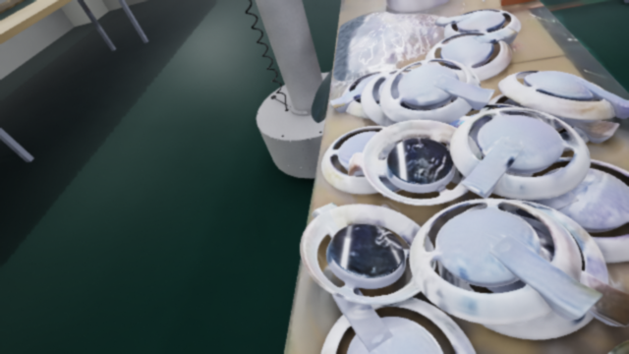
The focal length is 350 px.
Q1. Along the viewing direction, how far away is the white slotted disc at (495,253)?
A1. 27.9 centimetres from the camera.

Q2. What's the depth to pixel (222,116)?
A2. About 223.2 centimetres from the camera.

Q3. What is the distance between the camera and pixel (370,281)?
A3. Looks like 32.6 centimetres.

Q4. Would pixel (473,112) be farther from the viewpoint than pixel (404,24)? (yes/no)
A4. no

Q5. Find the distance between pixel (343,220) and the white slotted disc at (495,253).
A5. Estimated: 16.6 centimetres.

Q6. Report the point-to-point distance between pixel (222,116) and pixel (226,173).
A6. ~58.4 centimetres

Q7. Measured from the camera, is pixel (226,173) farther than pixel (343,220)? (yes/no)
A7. yes

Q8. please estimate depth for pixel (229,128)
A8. 210.9 centimetres.

